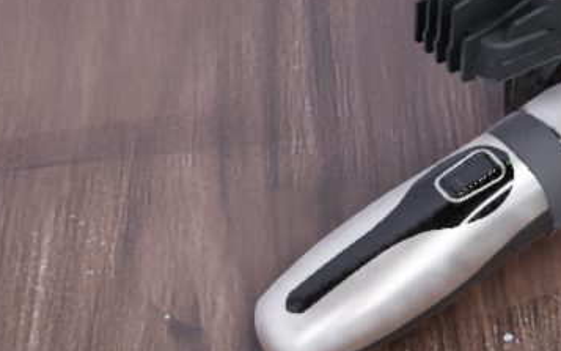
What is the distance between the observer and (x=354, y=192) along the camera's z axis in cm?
47.7

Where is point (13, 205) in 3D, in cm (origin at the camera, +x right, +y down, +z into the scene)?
(-9.8, 1.1, 49.9)

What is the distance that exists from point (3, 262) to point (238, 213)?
85mm

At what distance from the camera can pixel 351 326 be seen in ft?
1.339

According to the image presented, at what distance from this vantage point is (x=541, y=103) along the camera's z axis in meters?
0.433

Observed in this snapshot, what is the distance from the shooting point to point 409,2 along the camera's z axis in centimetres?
53.0

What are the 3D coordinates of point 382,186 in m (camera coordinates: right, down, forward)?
(0.036, 0.004, 0.476)

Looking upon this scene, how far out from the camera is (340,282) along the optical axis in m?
0.410

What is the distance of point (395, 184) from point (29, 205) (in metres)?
0.135

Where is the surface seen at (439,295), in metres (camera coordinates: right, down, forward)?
(0.049, 0.037, 0.416)

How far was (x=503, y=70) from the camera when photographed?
0.354 m

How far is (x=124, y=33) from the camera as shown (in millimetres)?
545

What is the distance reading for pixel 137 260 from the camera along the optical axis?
474 millimetres

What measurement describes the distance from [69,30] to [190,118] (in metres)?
0.076

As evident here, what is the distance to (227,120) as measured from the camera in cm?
50.7
